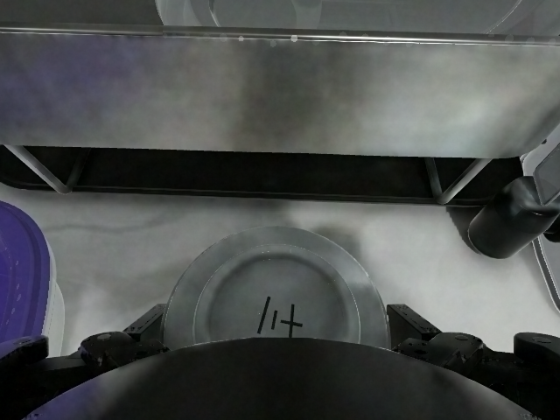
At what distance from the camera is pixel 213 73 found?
0.146m

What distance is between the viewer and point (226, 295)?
12.0 cm

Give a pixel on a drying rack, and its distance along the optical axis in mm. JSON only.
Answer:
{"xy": [94, 111], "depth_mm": 165}

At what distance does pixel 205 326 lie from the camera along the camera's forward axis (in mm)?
112

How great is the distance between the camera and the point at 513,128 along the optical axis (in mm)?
167

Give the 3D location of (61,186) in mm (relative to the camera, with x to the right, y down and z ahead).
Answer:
(-136, -14, 228)

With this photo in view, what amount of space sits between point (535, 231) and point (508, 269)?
0.042m

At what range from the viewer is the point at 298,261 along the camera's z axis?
126 mm

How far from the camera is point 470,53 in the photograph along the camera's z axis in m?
0.136

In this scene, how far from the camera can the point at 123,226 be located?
9.38 inches

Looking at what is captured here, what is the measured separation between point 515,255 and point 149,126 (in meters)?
0.227

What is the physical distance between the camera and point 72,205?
0.247 metres

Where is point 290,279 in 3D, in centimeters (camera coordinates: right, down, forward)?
(0.3, 2.3, 12.3)

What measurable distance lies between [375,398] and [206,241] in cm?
21.8

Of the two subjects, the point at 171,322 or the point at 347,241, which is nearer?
the point at 171,322

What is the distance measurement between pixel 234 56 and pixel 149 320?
0.101 meters

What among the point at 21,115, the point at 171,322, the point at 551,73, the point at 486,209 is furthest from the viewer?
the point at 486,209

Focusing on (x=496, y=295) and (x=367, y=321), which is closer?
(x=367, y=321)
